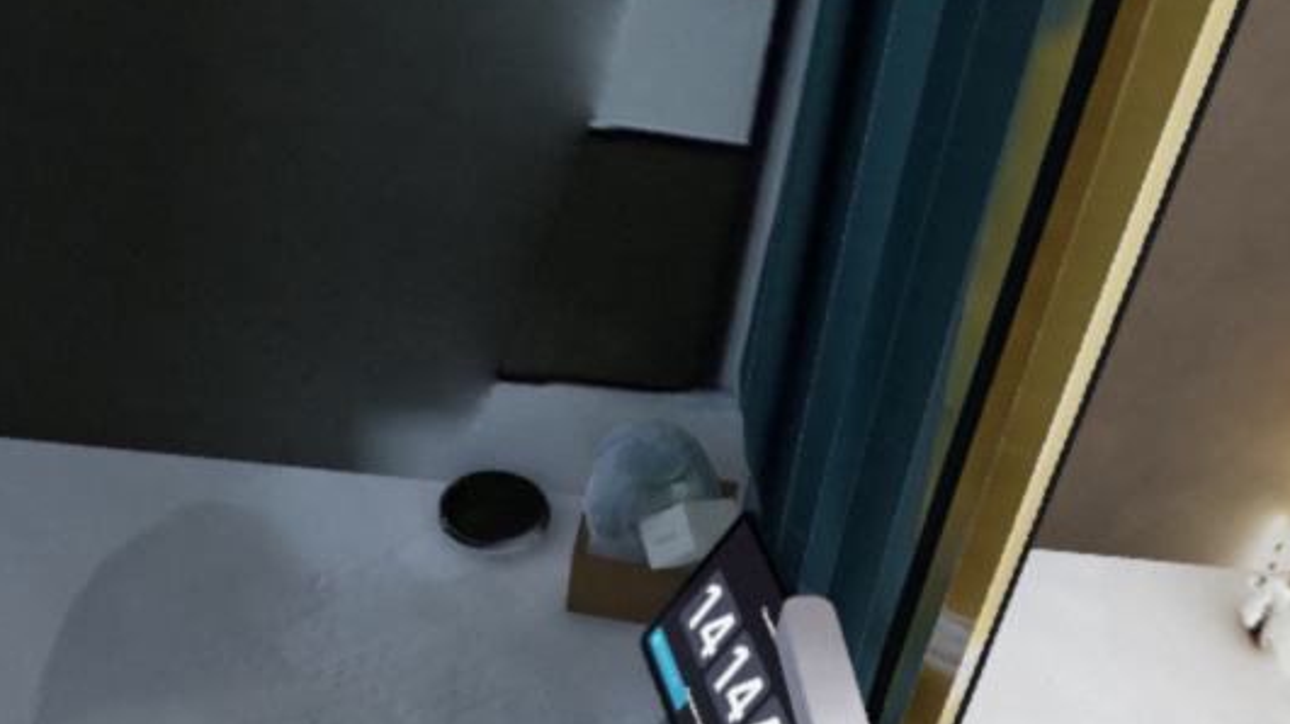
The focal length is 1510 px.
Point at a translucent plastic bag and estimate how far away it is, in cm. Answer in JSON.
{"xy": [637, 455], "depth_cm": 131.3}
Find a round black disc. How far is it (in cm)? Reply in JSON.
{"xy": [504, 528], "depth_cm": 141.1}
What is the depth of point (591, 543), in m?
1.357
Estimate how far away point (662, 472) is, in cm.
128.5
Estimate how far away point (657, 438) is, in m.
1.327
